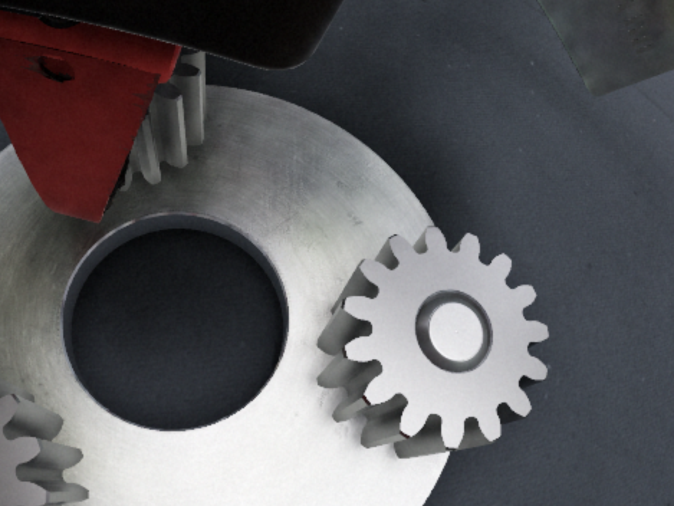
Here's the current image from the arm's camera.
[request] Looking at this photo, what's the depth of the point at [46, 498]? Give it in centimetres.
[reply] 6.1
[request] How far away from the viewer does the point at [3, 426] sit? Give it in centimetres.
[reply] 6.4
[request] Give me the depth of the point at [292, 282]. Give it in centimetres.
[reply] 11.3
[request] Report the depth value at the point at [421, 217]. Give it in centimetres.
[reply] 12.8
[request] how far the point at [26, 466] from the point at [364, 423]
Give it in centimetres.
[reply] 6.7
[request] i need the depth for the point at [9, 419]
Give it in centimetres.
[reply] 6.5
